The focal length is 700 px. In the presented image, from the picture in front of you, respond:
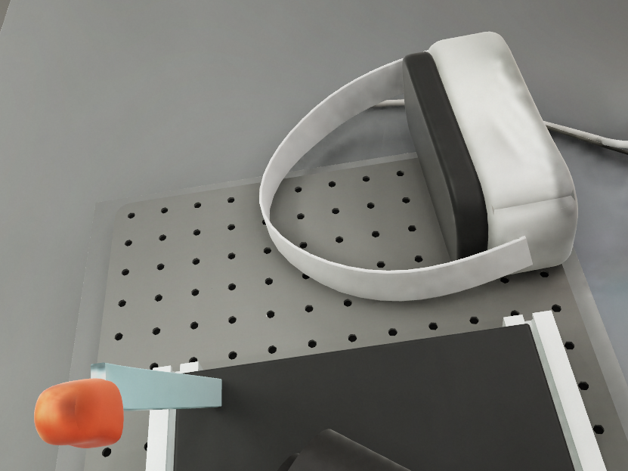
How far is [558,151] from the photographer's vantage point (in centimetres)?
41.0

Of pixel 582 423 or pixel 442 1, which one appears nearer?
pixel 582 423

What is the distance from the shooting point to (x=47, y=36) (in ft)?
2.302

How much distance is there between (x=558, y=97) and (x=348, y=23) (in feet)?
0.678

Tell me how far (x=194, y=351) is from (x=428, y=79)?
234 millimetres

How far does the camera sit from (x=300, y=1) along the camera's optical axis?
26.65 inches

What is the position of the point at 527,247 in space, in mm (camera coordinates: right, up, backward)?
(125, -7, -412)

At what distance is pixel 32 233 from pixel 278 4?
12.47 inches

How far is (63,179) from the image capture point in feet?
1.901

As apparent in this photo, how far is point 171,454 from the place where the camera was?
39.7cm

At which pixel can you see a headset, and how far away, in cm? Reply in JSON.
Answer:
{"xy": [453, 130], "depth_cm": 43.1}

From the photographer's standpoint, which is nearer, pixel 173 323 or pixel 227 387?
pixel 227 387

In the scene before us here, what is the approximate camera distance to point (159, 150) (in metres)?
0.583

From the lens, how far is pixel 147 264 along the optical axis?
19.69 inches

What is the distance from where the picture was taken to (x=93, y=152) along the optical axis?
593 millimetres

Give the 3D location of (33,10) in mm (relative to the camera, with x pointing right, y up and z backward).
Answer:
(-296, 237, -733)

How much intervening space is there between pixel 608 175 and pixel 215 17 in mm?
395

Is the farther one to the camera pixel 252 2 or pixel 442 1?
pixel 252 2
